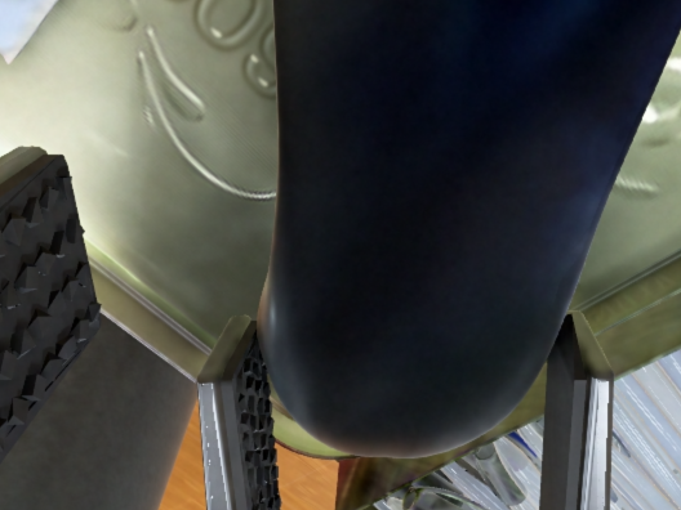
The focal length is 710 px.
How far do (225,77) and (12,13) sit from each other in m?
0.055

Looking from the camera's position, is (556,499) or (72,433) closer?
(556,499)

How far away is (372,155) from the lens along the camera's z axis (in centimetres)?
9.2

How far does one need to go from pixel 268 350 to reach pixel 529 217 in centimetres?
5.1

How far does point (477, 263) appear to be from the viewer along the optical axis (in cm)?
10.0

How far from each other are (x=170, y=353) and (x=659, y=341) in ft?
0.527

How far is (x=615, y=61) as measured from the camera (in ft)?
0.291

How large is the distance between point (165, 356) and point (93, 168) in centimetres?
6.8

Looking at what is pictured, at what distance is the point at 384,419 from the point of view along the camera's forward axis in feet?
0.397

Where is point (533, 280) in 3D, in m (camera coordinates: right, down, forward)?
(0.028, 0.004, 0.103)

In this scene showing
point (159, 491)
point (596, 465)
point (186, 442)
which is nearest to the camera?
point (596, 465)

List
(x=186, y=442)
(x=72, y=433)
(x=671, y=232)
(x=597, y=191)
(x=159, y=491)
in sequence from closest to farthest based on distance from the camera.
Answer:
(x=597, y=191) → (x=671, y=232) → (x=72, y=433) → (x=159, y=491) → (x=186, y=442)

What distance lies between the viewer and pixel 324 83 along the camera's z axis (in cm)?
8.9

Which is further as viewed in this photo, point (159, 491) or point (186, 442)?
point (186, 442)

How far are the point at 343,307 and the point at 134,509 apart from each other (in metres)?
0.470

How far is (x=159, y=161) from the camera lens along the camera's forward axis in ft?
0.726

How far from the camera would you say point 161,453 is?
565 mm

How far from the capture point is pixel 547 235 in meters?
0.099

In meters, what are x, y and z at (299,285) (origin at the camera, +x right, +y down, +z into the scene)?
(-0.006, 0.004, 0.104)

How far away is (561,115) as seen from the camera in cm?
9.1

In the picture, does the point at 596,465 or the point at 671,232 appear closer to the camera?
the point at 596,465

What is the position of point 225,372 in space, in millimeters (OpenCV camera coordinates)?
(-20, 20, 126)

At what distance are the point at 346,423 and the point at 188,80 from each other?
12.1 centimetres
